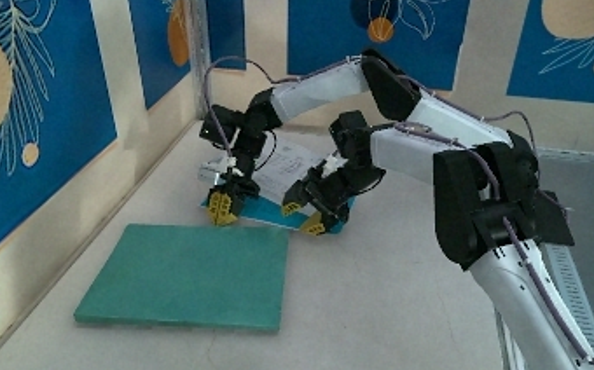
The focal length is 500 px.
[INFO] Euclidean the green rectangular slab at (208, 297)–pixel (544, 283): 484 millimeters.
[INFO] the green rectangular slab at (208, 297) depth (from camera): 790 millimeters.
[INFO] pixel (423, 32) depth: 1163 millimeters.
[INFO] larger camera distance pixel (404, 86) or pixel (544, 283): Pixel (404, 86).
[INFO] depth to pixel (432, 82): 1224 millimeters.
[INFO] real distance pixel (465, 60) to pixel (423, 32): 121 millimeters.
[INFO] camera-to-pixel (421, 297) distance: 818 millimeters.
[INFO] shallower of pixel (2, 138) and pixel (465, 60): Pixel (2, 138).
